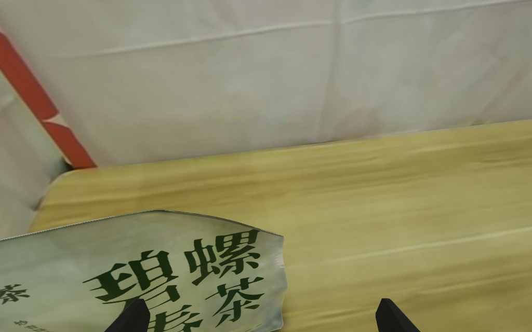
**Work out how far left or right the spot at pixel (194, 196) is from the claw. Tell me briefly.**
Roughly 95 millimetres left for the spot at pixel (194, 196).

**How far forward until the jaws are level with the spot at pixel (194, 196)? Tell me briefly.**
207 millimetres more.

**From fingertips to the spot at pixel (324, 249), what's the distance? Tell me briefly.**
202 millimetres away.

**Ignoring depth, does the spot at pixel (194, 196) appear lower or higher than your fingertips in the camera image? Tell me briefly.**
In the camera image, the spot at pixel (194, 196) appears higher than the fingertips.

